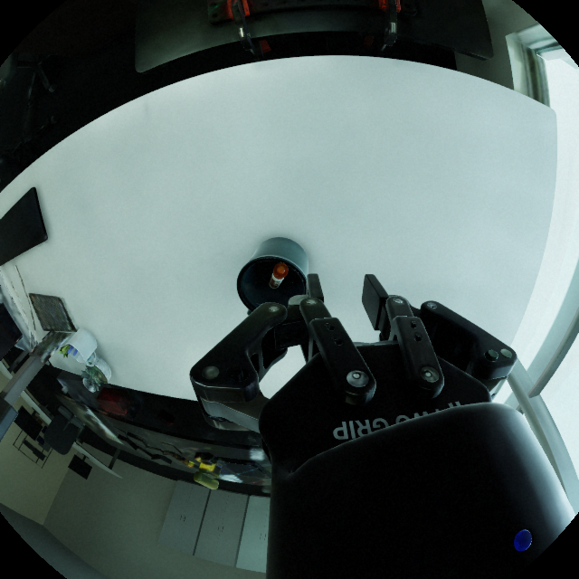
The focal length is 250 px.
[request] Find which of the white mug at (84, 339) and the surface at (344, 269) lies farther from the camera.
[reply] The white mug at (84, 339), by depth.
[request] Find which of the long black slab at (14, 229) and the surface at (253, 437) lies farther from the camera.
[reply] The surface at (253, 437), by depth.
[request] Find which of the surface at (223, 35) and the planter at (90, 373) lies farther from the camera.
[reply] The planter at (90, 373), by depth.
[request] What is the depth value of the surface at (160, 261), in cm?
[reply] 45.6 centimetres, roughly.
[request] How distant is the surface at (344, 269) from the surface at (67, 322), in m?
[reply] My estimate is 0.856 metres.
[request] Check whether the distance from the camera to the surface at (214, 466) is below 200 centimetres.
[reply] Yes.
